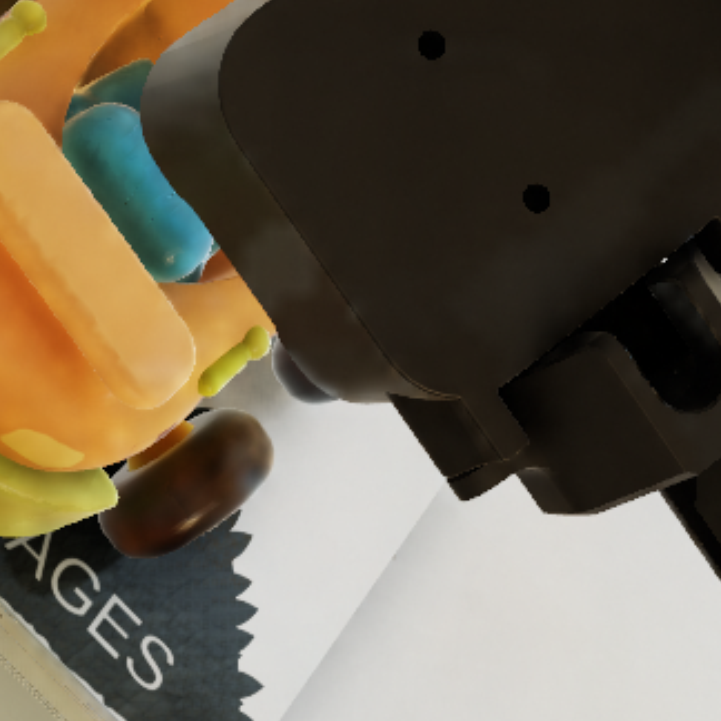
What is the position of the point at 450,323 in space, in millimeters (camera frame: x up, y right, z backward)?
(4, 10, -407)

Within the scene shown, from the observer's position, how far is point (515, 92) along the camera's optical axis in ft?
1.35

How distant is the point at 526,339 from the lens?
410 mm

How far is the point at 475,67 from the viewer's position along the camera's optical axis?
40.9cm

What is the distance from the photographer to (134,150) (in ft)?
1.79

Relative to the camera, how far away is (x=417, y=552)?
0.65 metres

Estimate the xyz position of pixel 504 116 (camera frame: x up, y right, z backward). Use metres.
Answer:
(0.026, 0.015, -0.410)

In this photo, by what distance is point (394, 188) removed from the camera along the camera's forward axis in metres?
0.41

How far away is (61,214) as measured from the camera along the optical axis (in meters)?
0.53

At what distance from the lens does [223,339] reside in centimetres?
55.8

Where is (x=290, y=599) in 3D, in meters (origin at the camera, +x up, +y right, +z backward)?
(-0.038, -0.011, -0.612)

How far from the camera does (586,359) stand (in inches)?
15.92
